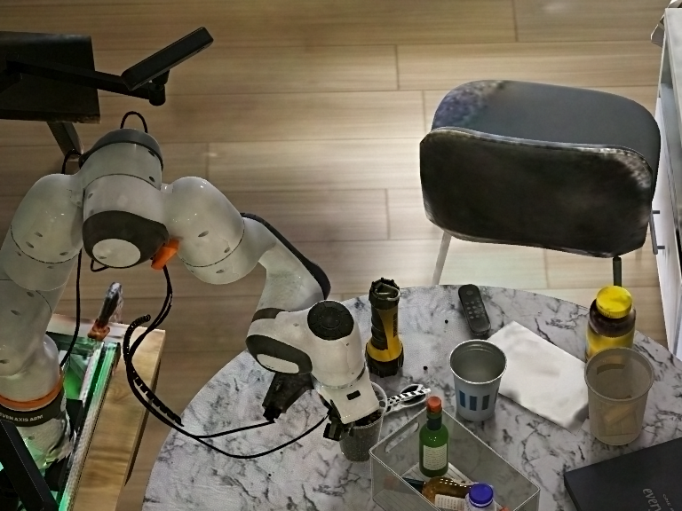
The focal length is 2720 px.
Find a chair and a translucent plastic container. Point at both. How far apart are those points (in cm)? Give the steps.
Chair: at (555, 167), depth ≈ 500.9 cm
Translucent plastic container: at (620, 418), depth ≈ 452.2 cm
Difference across the image ≈ 44.3 cm
Depth difference = 500.9 - 452.2 = 48.7 cm
Total distance = √(difference across the image² + depth difference²) = √(44.3² + 48.7²) = 65.8 cm
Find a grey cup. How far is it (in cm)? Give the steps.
Pixel: (476, 403)
Edge pixels: (477, 340), (477, 421)
Span in the image = 421 - 340 = 81 px
True span ≈ 14.2 cm
Depth = focal length × true span / span in the image = 2720 × 14.2 / 81 = 476.8 cm
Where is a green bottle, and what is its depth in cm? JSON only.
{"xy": [429, 433], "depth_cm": 445.2}
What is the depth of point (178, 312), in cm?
571.2
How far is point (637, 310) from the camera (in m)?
5.749
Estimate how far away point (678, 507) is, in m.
4.464
